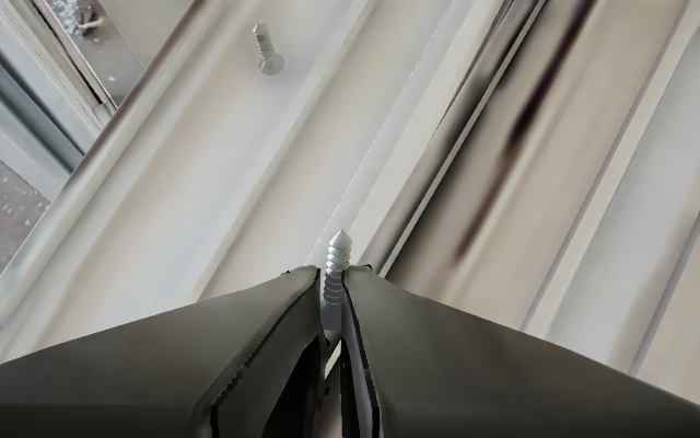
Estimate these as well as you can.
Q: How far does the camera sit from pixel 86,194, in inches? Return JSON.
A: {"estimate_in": 6.6}
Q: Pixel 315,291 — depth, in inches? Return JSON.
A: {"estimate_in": 3.4}
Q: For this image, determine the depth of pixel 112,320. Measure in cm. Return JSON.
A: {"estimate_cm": 15.8}
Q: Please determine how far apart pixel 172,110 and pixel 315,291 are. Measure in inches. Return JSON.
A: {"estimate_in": 4.3}
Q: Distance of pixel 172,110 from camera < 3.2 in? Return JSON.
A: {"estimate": false}
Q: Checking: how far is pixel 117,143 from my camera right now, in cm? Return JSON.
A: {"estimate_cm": 17.1}
